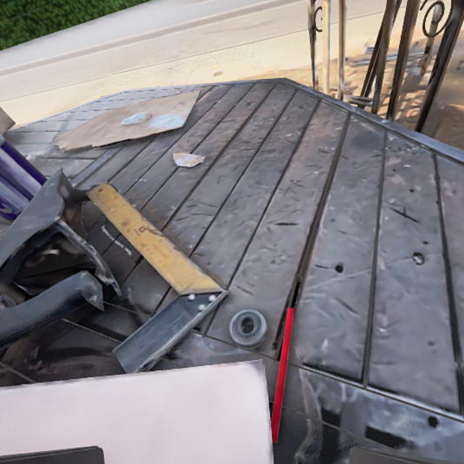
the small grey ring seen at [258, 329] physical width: 0.039 meters
